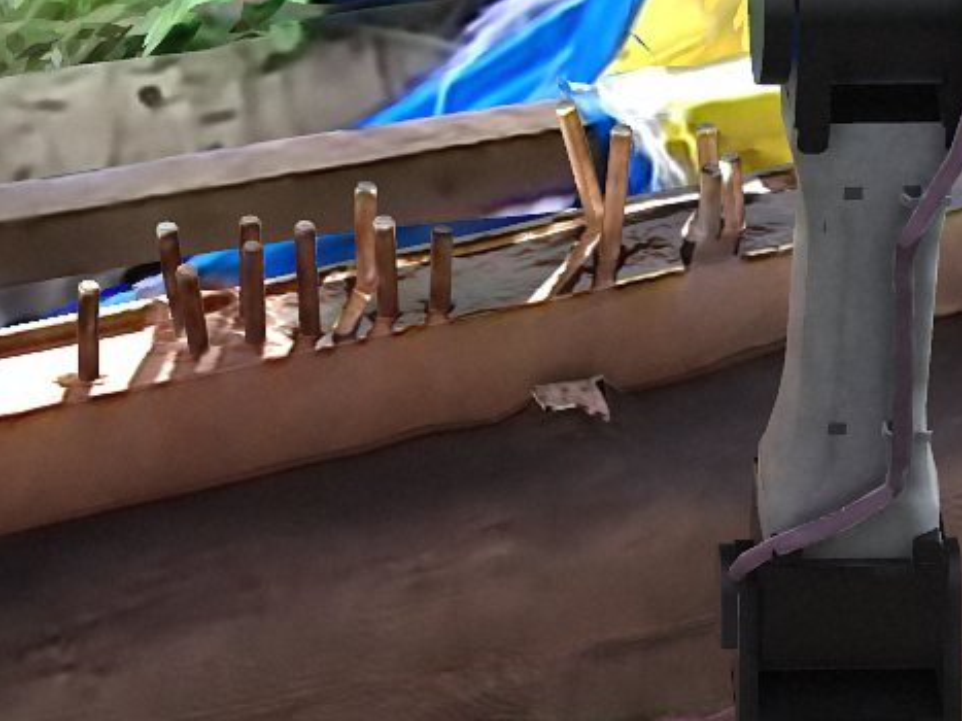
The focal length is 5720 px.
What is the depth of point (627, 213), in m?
2.412
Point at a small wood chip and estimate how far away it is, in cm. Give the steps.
Location: (565, 394)
Endpoints: (542, 406), (605, 397)
Size in the image = √((605 - 542)² + (406 - 397)²) = 64 px
Real size ≈ 2.7 cm
Distance = focal length × real size / size in the image = 5720 × 2.7 / 64 = 241.3 cm
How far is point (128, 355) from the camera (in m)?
2.331
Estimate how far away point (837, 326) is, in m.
1.997
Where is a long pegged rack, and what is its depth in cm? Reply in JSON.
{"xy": [116, 396], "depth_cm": 230.2}
